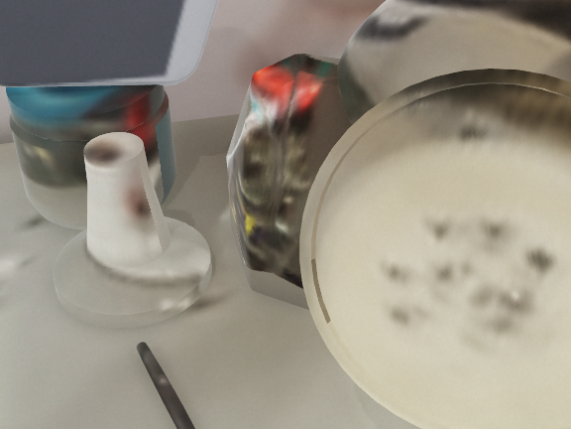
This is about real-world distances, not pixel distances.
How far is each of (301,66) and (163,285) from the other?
0.488ft

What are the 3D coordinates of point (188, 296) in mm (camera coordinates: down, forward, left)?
(46, 547, 55)

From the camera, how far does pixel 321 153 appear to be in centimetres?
53.8

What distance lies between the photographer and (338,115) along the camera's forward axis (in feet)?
1.826

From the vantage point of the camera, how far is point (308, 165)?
53.2cm

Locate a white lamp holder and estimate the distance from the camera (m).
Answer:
[167, 262], 0.550 m

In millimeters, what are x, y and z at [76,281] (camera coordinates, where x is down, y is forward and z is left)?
(38, 547, 118)

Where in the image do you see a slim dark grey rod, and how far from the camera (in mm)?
[182, 422], 477 mm

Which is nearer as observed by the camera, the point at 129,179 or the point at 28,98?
the point at 129,179

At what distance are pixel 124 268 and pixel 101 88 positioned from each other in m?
0.118

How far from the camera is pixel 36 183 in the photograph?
0.599 meters

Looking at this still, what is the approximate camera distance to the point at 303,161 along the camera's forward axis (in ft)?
1.744

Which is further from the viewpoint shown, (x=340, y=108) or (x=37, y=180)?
(x=37, y=180)

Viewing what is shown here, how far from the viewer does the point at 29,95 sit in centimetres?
58.3

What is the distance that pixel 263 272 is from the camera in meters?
0.548

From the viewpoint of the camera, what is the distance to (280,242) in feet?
1.733

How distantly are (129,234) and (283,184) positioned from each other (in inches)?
3.52

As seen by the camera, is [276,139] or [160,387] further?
[276,139]

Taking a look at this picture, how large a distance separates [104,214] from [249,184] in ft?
0.267
